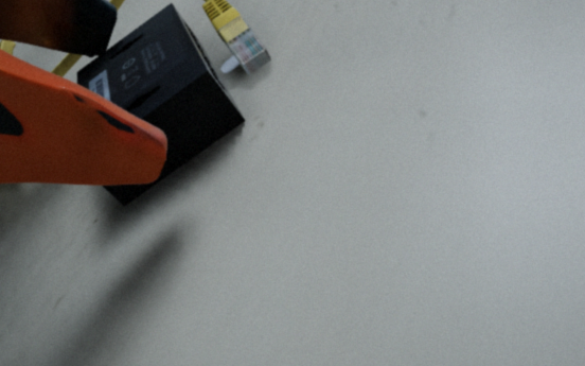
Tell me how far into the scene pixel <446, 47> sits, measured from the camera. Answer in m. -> 0.162 metres
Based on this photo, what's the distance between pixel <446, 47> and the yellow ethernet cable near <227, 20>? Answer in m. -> 0.090 metres
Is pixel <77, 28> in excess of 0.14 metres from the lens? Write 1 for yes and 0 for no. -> 1
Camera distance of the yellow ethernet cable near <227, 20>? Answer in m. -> 0.213 metres
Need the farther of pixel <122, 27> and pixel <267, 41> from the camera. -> Pixel <122, 27>
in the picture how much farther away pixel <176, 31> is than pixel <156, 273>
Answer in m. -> 0.056 metres
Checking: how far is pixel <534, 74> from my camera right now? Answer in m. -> 0.137 metres
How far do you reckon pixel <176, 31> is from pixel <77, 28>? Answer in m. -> 0.052 metres
